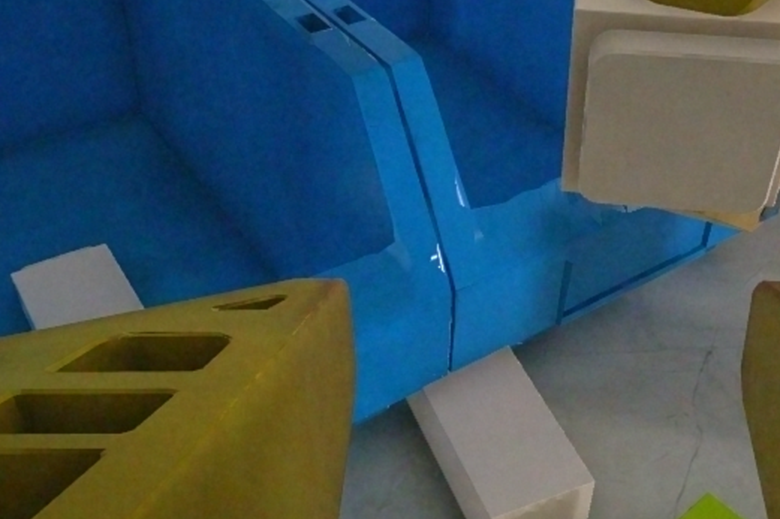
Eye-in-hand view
Q1. distance gripper fingertips→the white block at column 517, row 500?
A1. ~16.8 cm

Q2. distance gripper fingertips→the small white toy brick at column 634, row 74?
A2. ~3.9 cm

Q3. distance gripper fingertips→pixel column 611, row 403?
A3. ~22.5 cm

